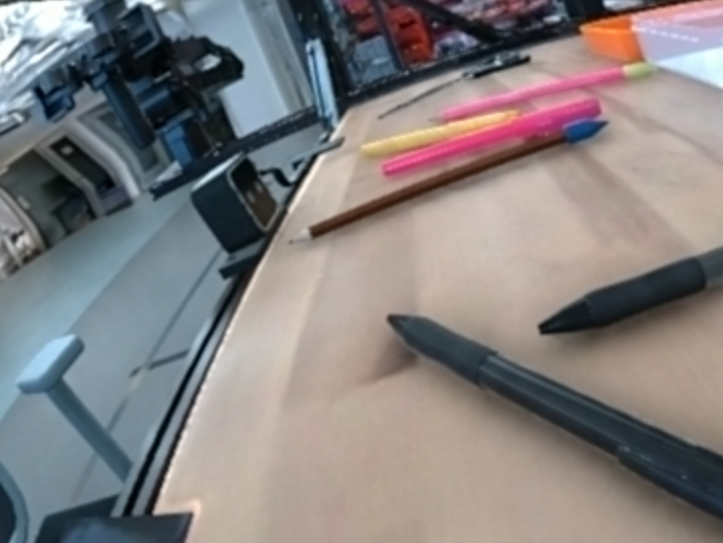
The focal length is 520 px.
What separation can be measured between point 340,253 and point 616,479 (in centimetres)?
17.8

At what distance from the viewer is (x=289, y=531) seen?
4.52 inches

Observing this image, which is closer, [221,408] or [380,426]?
[380,426]

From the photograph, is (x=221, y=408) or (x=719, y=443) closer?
(x=719, y=443)

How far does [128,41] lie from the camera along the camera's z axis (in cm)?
53.6

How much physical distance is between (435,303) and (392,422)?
53mm

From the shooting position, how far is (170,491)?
0.485ft

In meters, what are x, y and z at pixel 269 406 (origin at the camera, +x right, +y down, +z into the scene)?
(-0.031, 0.043, 0.164)

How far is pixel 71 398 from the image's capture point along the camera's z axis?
2.413 feet

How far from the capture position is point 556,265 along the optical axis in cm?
16.2

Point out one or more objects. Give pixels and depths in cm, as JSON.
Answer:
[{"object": "pink highlighter", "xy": [530, 122], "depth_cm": 28.1}, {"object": "pink pencil", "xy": [637, 71], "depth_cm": 31.8}, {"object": "black handled scissors", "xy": [485, 71], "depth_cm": 52.1}]

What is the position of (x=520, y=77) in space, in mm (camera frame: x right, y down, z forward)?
(146, -189, 458)

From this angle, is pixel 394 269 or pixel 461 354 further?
pixel 394 269

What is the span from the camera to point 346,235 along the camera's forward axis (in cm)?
26.6

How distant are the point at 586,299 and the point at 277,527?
0.323 ft

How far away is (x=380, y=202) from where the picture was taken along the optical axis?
267 mm

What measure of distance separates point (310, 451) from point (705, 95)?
288 mm

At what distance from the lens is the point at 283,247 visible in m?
0.292
